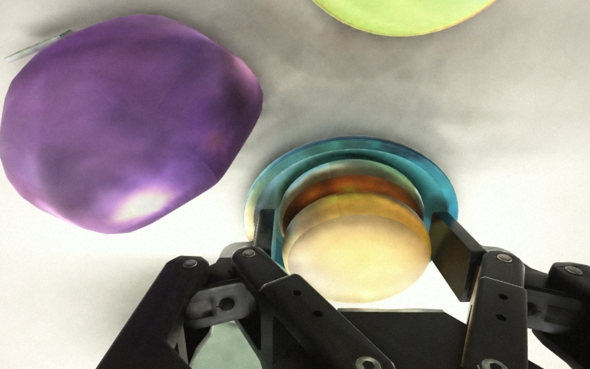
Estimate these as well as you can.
How much further away from here is the spot at <469, 253> than the purple toy vegetable at <153, 113>? Report lengths in mm. Just the number.
=> 38
Depth of the spot at <522, 155> from the viewer? Report lengths in mm. Just the number.
=> 164
Measure the straight-line distance from the spot at <351, 264> to the purple toy vegetable at <153, 113>. Report lengths in mm. Just the number.
=> 99
distance from camera to the spot at <81, 327>? Report lengths in mm. Just the number.
=> 256
Quick check: how far is the spot at <307, 339> from the spot at <68, 133>? Report lengths in mm. Just the number.
=> 77
Let me know the depth of the spot at <307, 339>. Report lengths in mm. Just the number.
=> 80
Depth comparison between the spot at <351, 264> and the spot at <68, 133>: which is farther?
=> spot at <351, 264>
